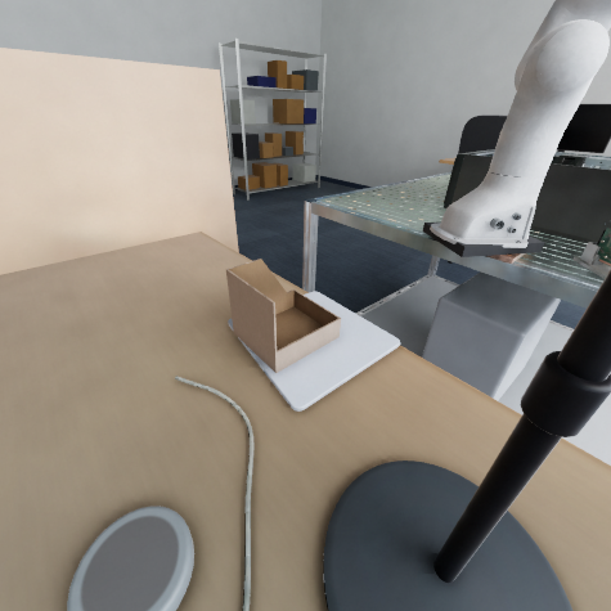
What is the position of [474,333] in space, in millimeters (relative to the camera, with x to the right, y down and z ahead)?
(557, 93, 1015)

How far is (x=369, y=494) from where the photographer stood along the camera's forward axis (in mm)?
325

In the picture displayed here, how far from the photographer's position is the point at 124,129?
0.782 metres

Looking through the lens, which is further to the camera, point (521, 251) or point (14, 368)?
point (521, 251)

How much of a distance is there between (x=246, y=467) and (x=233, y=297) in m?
0.252

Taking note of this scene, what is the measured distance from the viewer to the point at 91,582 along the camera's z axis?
0.842 feet

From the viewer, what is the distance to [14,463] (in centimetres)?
35.8

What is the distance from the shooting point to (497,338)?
37.92 inches

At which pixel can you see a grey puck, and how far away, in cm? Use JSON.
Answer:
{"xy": [135, 587], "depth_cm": 25.5}

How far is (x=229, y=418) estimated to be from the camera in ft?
1.367

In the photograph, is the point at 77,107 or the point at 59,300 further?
the point at 77,107

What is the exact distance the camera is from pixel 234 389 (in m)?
0.460

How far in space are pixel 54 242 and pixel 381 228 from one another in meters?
0.894

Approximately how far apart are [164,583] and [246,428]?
0.166 meters

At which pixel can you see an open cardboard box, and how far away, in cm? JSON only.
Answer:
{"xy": [255, 296], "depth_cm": 44.0}

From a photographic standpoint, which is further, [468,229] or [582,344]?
[468,229]

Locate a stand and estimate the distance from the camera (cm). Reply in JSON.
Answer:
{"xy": [440, 555], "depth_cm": 25.9}

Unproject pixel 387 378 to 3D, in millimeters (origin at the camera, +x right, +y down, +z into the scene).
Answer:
(130, 115, 485)

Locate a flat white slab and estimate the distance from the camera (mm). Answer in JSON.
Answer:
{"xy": [344, 363], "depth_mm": 500}

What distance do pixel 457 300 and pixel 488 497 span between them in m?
0.958

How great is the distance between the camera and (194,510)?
0.323m
